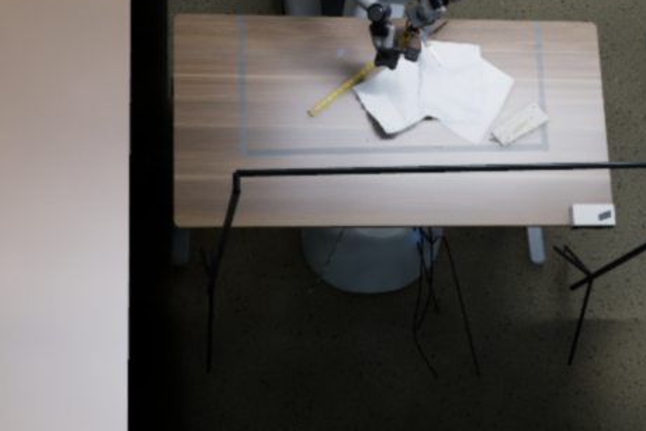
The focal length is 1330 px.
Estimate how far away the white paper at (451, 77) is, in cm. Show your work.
Real size ≈ 27.3 cm
Opposite edges: (450, 120), (452, 43)
Size in the image = √((452 − 450)² + (120 − 43)²) = 77 px
Depth = focal length × real size / size in the image = 1330 × 27.3 / 77 = 471.5 cm
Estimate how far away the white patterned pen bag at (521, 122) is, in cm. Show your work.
Real size ≈ 19.8 cm
Opposite edges: (495, 141), (541, 110)
Size in the image = √((541 − 495)² + (141 − 110)²) = 55 px
Depth = focal length × real size / size in the image = 1330 × 19.8 / 55 = 478.8 cm
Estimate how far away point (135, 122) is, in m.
5.21
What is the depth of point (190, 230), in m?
5.12
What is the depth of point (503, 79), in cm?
455.8
